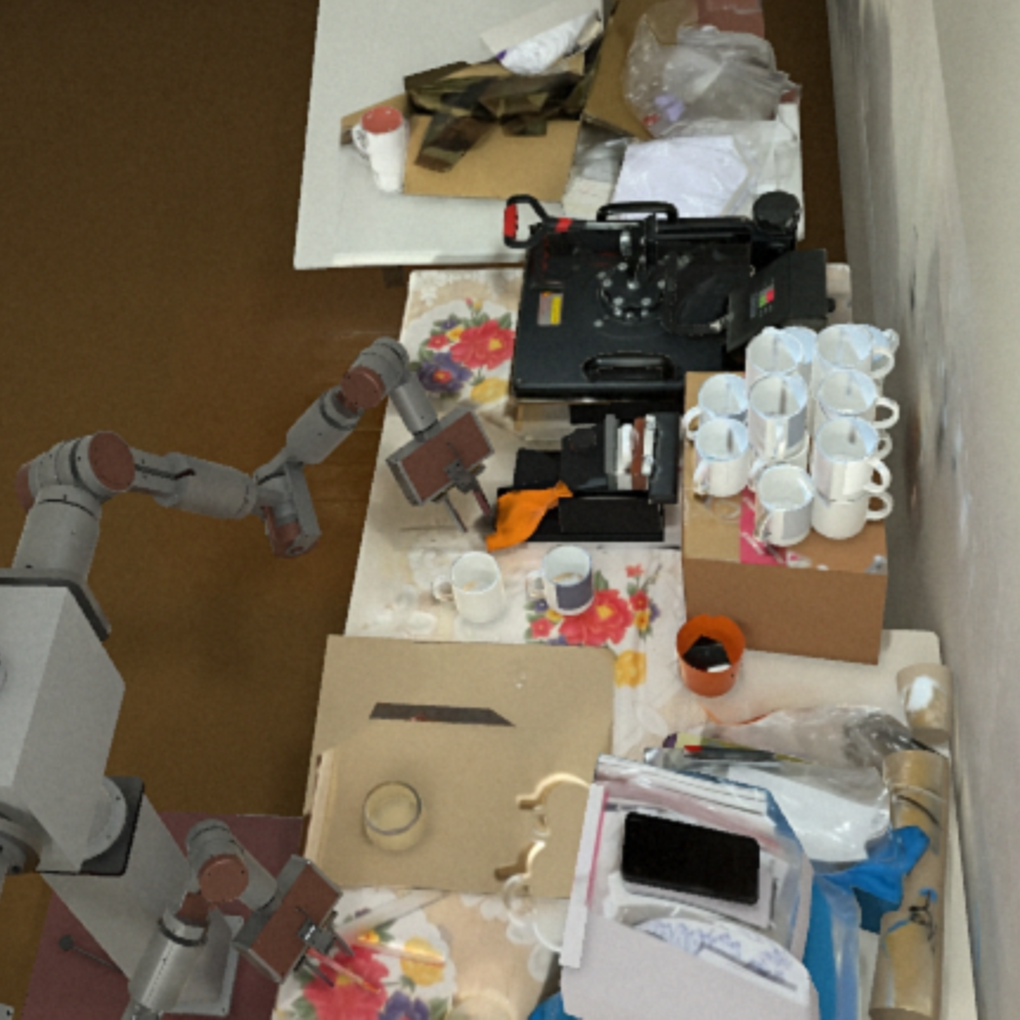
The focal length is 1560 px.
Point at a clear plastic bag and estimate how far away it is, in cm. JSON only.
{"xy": [659, 98], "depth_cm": 315.8}
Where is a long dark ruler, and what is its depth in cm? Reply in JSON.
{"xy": [460, 713], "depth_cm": 247.0}
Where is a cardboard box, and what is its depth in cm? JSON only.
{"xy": [718, 562], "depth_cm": 227.8}
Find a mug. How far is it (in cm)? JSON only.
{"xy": [841, 353], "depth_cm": 230.2}
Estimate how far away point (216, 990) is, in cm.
269.5
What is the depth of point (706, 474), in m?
2.305
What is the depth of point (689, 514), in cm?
232.7
